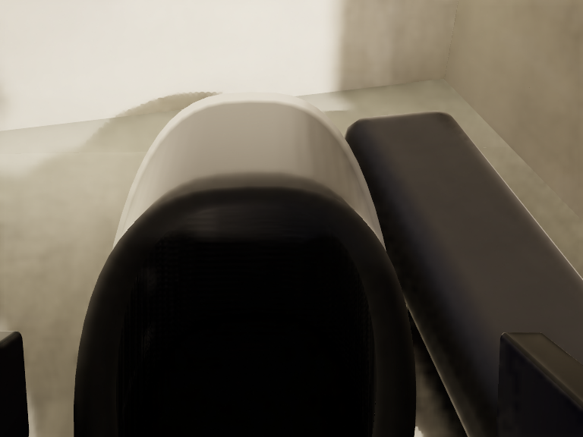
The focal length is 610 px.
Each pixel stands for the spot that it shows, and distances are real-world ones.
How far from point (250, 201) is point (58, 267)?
117mm

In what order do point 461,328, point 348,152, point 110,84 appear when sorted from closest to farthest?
1. point 461,328
2. point 348,152
3. point 110,84

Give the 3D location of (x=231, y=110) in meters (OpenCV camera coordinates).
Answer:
(-0.022, -0.040, 0.229)

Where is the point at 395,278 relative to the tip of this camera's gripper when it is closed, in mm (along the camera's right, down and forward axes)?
(27, -16, 3)

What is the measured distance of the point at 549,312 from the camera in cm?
17.5

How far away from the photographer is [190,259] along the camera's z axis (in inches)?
6.04

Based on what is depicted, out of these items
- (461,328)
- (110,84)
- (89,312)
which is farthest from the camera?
(110,84)

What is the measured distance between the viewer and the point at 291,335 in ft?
0.559

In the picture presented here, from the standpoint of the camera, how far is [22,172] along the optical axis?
280 mm

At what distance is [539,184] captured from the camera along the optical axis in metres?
0.275

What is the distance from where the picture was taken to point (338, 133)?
23.2 cm

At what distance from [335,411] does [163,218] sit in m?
0.063

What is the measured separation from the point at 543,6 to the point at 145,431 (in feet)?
0.748

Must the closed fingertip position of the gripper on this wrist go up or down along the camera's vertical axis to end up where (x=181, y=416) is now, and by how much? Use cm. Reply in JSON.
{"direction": "down", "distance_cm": 2.0}

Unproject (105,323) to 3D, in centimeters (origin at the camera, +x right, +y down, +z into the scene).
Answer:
(-3.6, 2.0, 11.9)

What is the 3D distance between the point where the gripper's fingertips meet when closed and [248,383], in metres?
0.038

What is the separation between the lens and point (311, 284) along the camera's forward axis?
16.0 centimetres

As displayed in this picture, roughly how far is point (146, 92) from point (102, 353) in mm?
223

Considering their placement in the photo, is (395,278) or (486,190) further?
(486,190)

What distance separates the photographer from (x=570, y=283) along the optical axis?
0.603 ft

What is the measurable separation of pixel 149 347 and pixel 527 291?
109 mm

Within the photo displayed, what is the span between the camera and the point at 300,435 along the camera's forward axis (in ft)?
0.483

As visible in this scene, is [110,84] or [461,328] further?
[110,84]

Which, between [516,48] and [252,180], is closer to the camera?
[252,180]

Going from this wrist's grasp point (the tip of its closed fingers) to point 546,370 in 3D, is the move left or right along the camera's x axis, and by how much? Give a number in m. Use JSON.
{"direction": "right", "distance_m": 0.042}

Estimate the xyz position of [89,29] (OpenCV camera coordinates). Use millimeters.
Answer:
(-94, -89, 288)

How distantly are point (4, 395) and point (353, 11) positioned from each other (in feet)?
0.869
